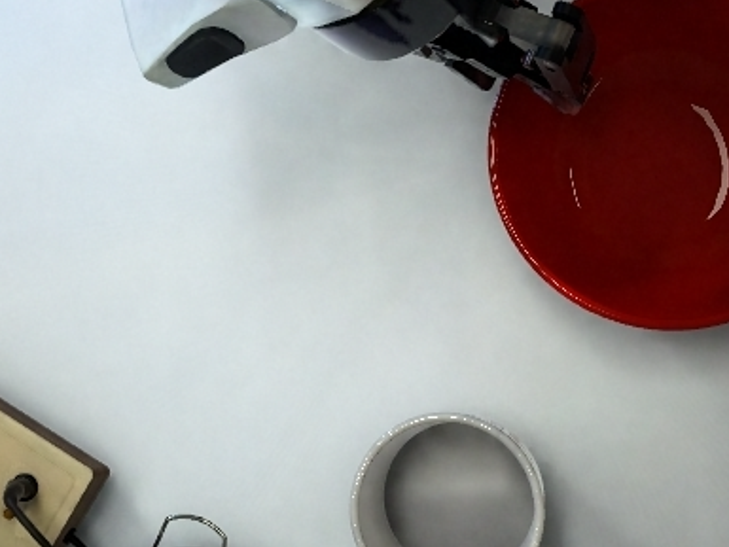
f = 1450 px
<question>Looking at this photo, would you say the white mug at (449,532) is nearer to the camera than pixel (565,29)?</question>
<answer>no</answer>
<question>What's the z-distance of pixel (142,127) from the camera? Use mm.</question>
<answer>753 millimetres</answer>
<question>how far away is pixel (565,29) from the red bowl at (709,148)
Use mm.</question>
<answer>172 millimetres</answer>
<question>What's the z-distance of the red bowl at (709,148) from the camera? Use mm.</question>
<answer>710 millimetres</answer>
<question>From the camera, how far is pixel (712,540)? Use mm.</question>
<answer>698 millimetres</answer>
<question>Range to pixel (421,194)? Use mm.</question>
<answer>731 millimetres</answer>
